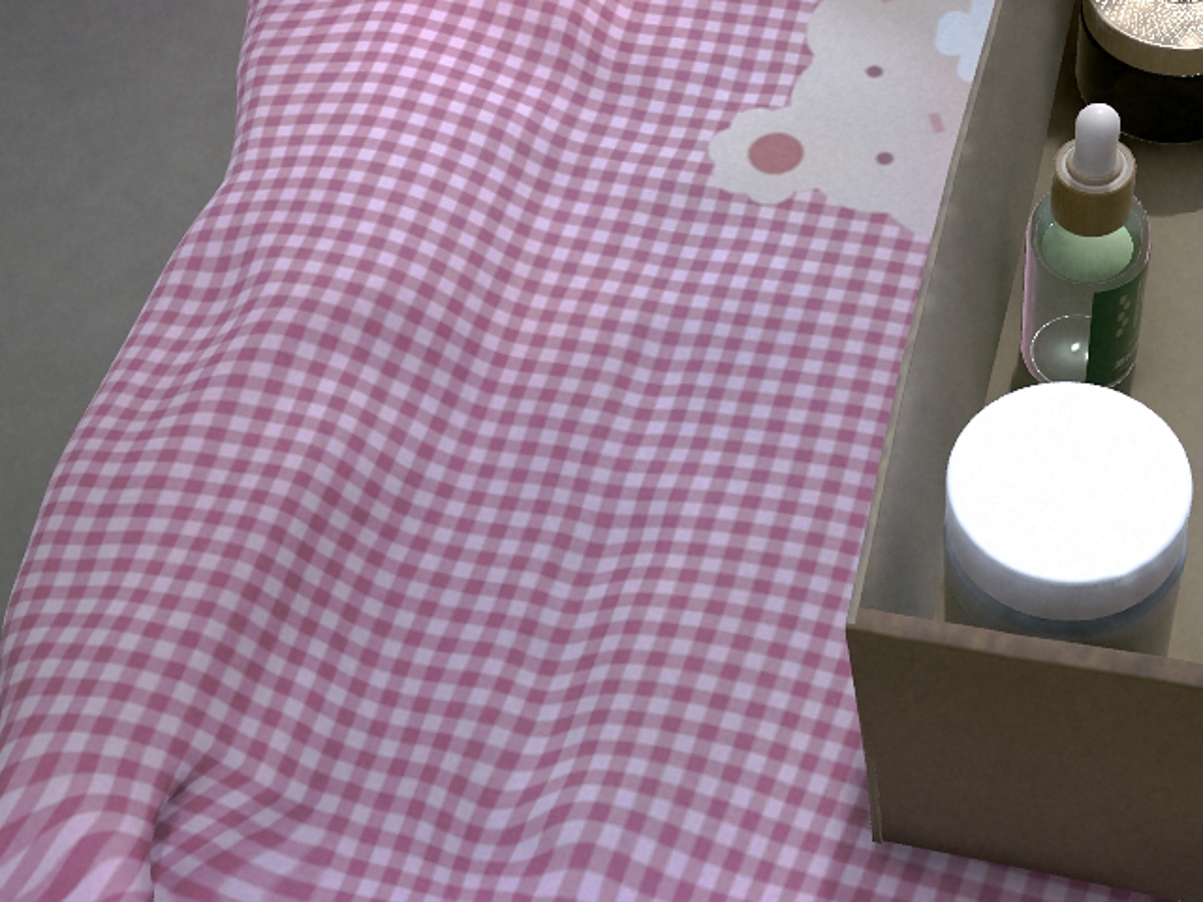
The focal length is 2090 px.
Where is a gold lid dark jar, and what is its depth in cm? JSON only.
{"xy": [1156, 98], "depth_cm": 58.2}
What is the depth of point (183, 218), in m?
1.201
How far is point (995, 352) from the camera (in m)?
0.560
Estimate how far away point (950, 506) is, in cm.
42.0
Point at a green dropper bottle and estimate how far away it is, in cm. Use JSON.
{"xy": [1064, 297], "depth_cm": 51.9}
